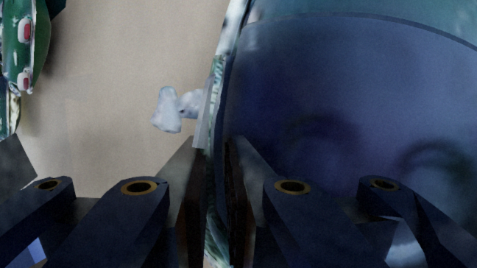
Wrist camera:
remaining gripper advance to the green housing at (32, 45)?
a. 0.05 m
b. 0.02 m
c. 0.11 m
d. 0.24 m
c
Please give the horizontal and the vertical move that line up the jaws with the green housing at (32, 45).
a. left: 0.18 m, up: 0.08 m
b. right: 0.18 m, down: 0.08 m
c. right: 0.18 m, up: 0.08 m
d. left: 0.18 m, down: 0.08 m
a
